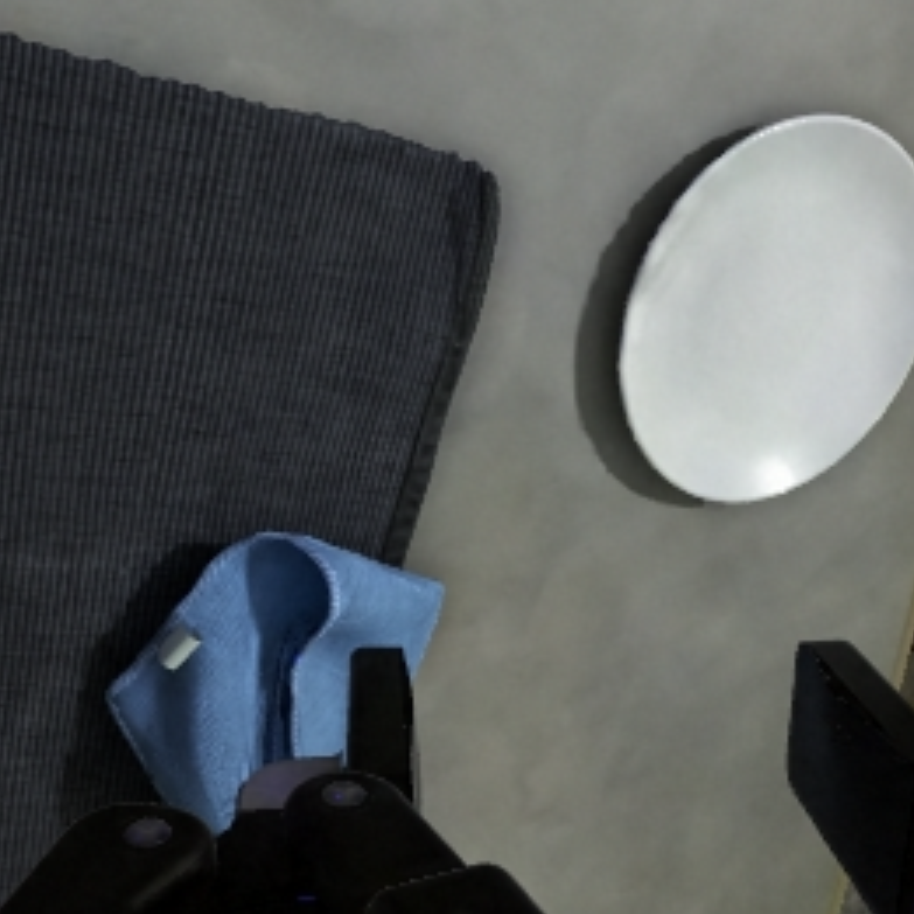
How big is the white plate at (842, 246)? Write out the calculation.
Actual size ≈ 13.9 cm
Opposite edges: (686, 491), (870, 123)
Apparent size = √((870 − 686)² + (491 − 123)²) = 411 px
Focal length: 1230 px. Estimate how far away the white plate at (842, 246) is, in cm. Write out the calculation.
Distance from the camera = focal length × actual size / apparent size = 1230 × 13.9 / 411 = 41.6 cm
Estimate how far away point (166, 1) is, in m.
0.314
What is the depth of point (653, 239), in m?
0.394
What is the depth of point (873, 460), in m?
0.504
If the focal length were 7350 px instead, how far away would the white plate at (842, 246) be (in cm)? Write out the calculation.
Distance from the camera = focal length × actual size / apparent size = 7350 × 13.9 / 411 = 248.6 cm
